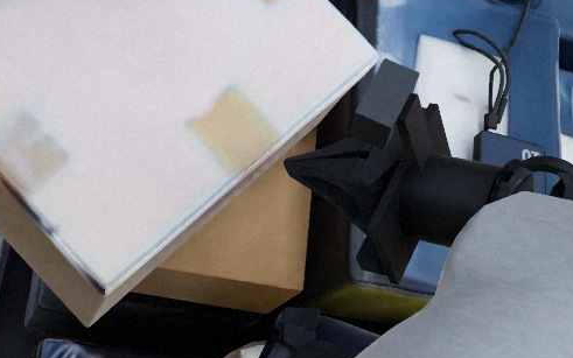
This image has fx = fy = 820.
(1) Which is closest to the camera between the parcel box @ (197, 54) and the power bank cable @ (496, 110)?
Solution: The parcel box.
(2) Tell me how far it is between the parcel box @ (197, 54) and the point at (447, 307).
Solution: 38.2 centimetres.
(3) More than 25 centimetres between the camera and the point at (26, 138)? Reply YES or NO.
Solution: YES.
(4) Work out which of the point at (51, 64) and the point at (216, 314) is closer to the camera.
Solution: The point at (51, 64).
